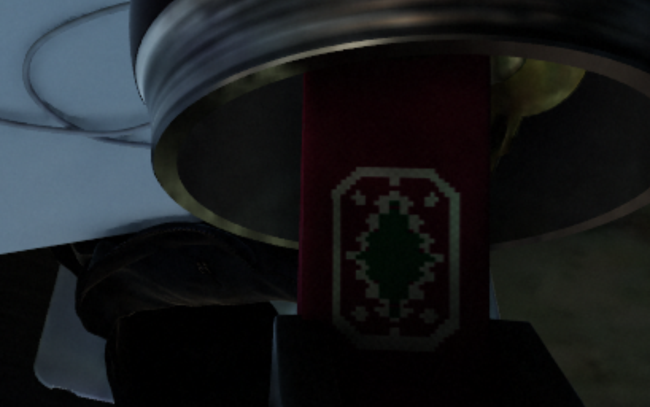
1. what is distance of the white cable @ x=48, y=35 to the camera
Roughly 53.5 centimeters
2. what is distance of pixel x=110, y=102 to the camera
Roughly 61.3 centimeters
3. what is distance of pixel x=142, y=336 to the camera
Roughly 107.8 centimeters
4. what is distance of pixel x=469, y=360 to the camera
Roughly 16.4 centimeters
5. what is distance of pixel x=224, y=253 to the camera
Roughly 83.0 centimeters
